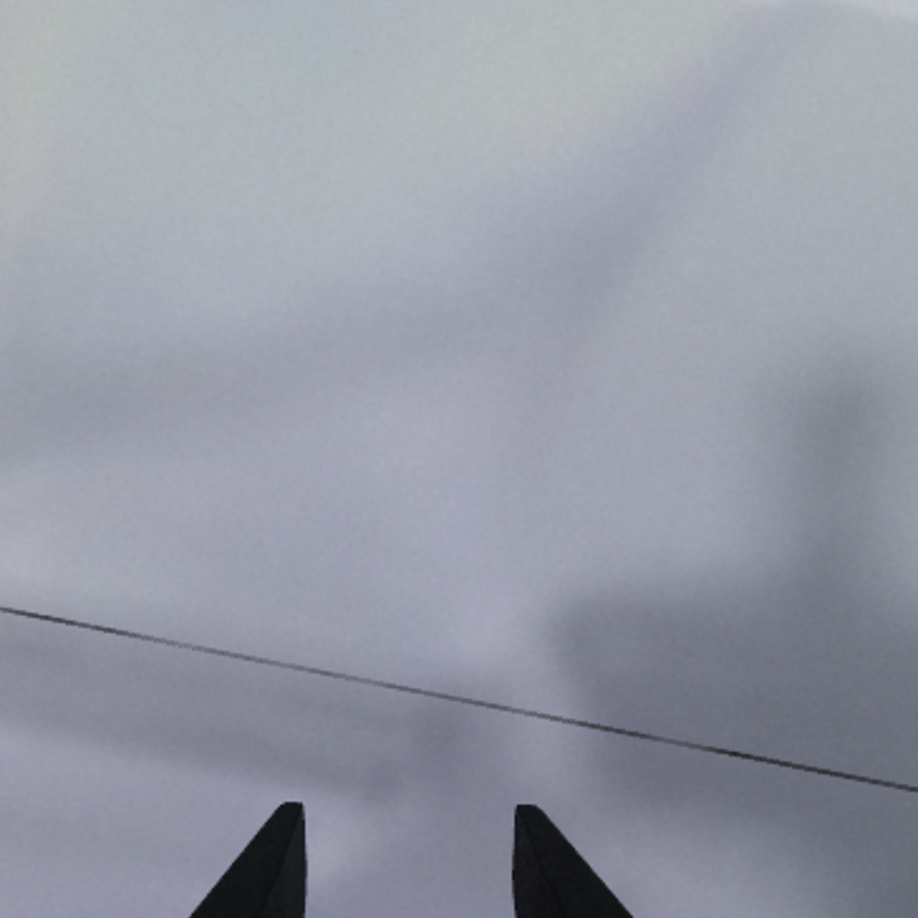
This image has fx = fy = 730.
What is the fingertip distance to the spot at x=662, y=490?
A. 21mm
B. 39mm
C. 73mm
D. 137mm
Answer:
D
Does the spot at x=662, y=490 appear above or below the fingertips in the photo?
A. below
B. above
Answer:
B
